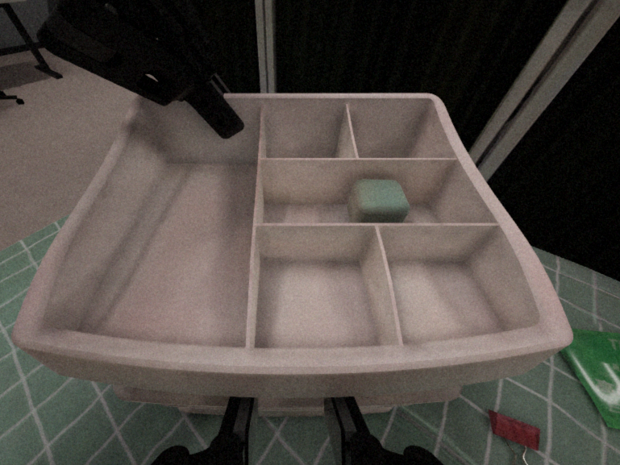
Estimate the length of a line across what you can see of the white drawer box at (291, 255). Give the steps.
Physical size: about 21.5 cm
Opposite edges: (45, 255), (536, 255)
Size in the image = 536 - 45 = 491 px
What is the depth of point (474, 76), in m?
0.492
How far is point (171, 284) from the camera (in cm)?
12.8
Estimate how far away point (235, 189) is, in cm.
17.9
